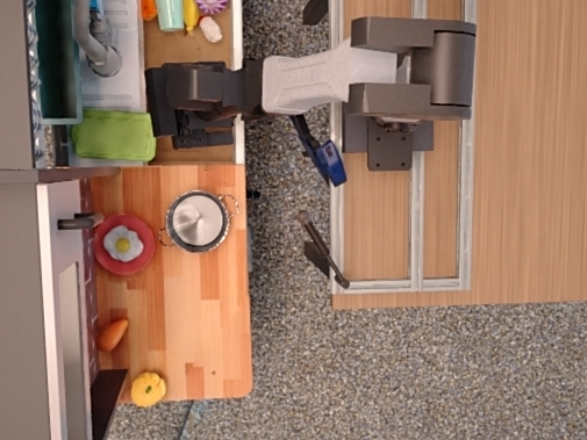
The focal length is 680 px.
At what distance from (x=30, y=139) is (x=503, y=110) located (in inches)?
32.31

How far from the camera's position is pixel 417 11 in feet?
3.534

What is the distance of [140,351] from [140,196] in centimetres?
25.0

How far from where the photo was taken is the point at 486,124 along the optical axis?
3.704 feet

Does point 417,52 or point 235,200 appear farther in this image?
point 235,200

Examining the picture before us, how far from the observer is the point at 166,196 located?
42.16 inches

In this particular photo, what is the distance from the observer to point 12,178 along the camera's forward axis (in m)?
0.538

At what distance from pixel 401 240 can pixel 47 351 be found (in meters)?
0.676

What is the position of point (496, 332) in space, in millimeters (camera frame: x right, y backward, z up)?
(516, -1729, -286)

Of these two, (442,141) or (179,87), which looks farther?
(442,141)

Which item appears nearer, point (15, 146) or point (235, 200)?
point (15, 146)

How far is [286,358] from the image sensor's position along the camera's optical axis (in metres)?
1.663

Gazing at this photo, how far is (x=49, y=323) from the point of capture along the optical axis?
1.909 feet

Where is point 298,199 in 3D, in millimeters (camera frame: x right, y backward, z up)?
(11, -1635, 50)

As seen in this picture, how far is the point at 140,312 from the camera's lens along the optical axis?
1080 mm

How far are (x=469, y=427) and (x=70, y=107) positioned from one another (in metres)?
1.286

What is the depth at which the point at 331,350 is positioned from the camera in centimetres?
167.6
